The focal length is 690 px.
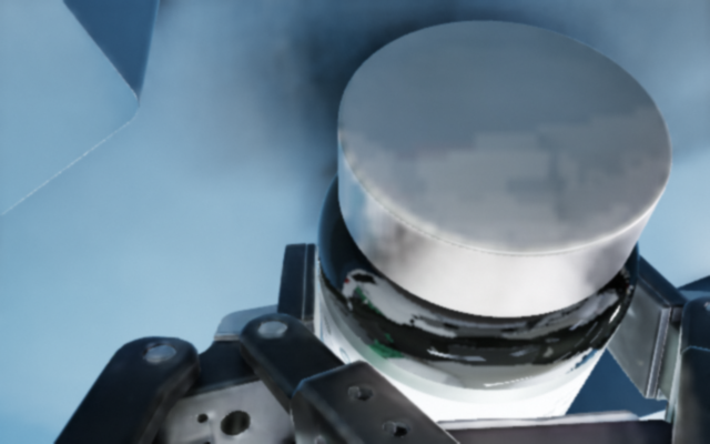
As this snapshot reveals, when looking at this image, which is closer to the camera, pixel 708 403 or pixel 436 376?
pixel 708 403

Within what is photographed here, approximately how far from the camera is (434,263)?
10.4 cm

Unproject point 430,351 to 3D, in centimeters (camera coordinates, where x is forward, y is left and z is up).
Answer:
(11.7, -1.3, -2.2)

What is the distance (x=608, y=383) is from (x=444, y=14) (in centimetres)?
14.2

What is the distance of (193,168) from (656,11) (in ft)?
0.36

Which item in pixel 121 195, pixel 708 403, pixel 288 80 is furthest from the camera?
pixel 121 195

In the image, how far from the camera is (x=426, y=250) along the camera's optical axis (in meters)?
0.10

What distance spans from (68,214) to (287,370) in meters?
0.10

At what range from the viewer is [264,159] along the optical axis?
0.17 meters

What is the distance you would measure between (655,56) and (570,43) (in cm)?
3.7

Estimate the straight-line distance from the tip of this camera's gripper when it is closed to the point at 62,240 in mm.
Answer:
102

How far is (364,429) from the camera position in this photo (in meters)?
0.09

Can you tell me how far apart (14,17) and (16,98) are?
1.4cm

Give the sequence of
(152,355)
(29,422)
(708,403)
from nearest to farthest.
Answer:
1. (708,403)
2. (152,355)
3. (29,422)

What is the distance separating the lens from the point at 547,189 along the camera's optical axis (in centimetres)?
10.4

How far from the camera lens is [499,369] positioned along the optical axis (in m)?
0.12

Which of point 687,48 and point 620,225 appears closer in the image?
point 620,225

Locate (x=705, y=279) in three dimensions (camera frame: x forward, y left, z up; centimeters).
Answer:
(22.2, -11.3, -1.8)

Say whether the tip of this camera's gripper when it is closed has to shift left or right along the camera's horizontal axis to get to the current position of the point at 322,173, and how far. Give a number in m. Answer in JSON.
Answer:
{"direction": "left", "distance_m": 0.031}

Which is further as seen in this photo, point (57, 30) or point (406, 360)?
point (406, 360)

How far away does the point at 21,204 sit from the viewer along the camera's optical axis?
0.17 meters

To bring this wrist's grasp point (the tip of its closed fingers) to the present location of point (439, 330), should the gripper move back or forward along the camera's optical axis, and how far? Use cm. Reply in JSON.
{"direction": "back", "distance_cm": 5.7}

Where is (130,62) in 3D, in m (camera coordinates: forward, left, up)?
(0.104, 0.034, 0.024)

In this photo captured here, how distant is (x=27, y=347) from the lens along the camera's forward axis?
0.740ft

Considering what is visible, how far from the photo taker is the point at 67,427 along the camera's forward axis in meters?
0.10

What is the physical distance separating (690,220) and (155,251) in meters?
0.15

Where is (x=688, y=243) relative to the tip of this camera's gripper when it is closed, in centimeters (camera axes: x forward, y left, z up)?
(3.4, -7.7, 0.4)
